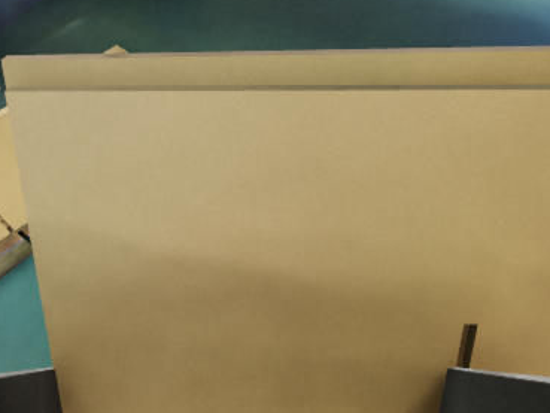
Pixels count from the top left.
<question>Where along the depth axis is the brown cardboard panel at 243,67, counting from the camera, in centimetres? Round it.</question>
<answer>10</answer>
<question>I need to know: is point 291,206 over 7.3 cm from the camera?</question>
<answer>yep</answer>
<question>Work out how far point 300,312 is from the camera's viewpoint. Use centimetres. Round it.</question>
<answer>12</answer>
